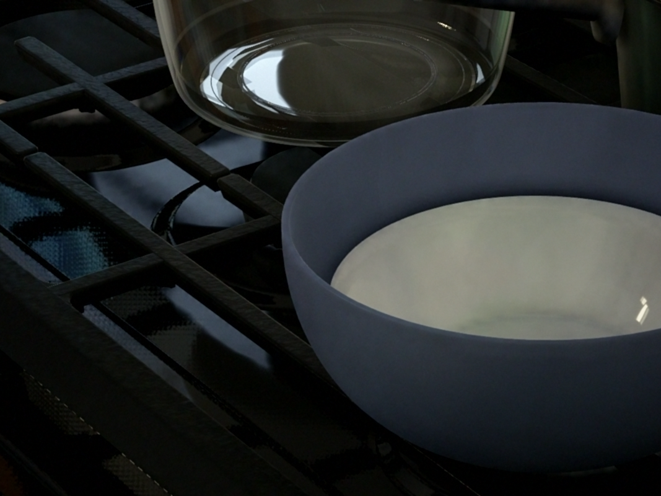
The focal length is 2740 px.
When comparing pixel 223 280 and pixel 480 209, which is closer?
pixel 480 209

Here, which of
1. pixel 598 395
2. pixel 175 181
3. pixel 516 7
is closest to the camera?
pixel 598 395

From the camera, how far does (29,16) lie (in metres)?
1.349

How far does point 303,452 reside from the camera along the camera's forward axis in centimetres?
100.1

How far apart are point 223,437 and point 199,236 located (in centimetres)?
25.9

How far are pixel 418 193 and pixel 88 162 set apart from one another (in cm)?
29.1

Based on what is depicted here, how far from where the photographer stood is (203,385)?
1044 mm

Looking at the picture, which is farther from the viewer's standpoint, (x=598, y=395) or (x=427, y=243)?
(x=427, y=243)

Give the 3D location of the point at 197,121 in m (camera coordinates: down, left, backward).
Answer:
(-0.057, 0.060, -1.242)

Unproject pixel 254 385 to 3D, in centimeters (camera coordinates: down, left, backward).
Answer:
(5.2, 2.9, -104.4)

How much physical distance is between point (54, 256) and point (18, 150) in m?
0.070

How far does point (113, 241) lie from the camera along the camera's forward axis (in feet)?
3.773

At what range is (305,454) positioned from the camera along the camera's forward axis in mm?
1000

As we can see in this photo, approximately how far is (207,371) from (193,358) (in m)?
0.012

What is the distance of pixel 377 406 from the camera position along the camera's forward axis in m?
0.853

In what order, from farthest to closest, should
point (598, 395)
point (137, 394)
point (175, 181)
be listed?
point (175, 181) > point (137, 394) > point (598, 395)

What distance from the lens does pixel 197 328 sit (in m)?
1.083

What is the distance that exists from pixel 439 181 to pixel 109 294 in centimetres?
13.0

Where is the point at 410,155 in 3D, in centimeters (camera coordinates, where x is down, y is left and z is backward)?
(-3.2, -2.8, -95.1)

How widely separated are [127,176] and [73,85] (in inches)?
3.02

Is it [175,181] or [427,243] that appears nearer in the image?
[427,243]

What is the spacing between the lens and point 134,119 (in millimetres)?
1107

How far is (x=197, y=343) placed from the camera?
1073 millimetres
